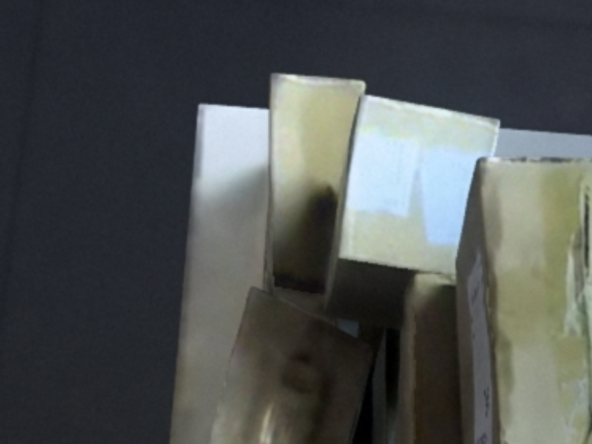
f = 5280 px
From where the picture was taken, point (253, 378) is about 372 centimeters away.
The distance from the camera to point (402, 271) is 366 centimeters.
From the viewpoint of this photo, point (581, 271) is 345 centimeters away.
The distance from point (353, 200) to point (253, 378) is 15 centimeters.
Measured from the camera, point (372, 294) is 369 centimeters away.
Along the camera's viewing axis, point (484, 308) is 349 centimeters out.
